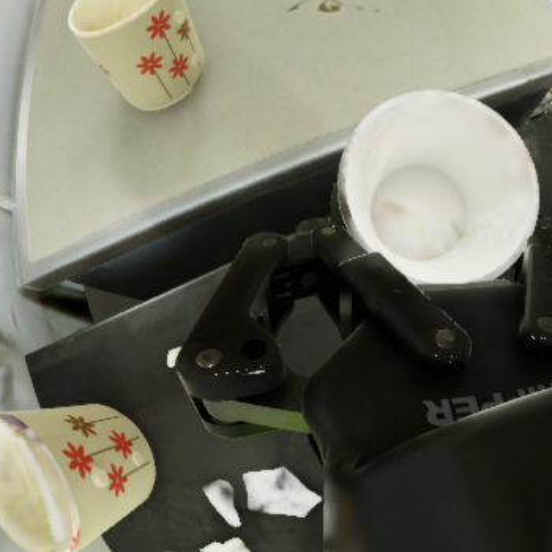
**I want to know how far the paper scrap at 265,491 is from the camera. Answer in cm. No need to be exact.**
22

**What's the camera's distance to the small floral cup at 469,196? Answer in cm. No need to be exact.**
14

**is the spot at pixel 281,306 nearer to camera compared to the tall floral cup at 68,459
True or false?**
true

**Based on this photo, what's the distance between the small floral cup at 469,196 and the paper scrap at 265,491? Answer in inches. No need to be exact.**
8

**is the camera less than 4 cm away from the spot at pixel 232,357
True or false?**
false

